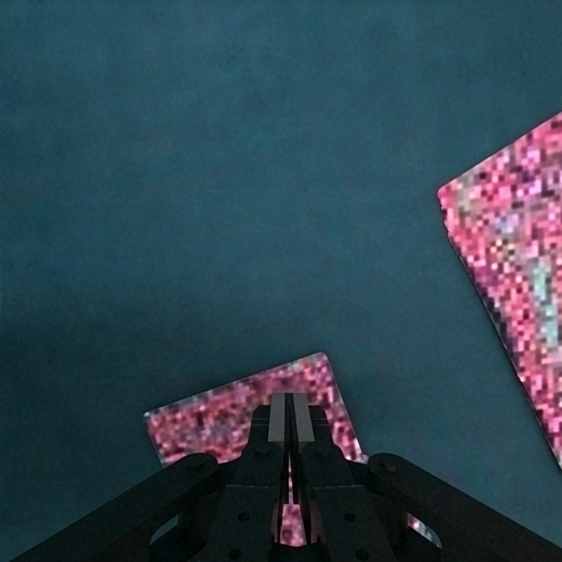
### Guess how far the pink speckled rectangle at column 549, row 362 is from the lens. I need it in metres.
0.158 m

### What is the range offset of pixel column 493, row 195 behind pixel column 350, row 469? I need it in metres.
0.041 m

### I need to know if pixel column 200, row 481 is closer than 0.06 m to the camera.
no

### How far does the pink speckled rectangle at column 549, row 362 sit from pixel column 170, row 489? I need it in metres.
0.157 m

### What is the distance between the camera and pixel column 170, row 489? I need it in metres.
0.093 m

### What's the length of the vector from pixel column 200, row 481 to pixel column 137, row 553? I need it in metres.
0.019 m

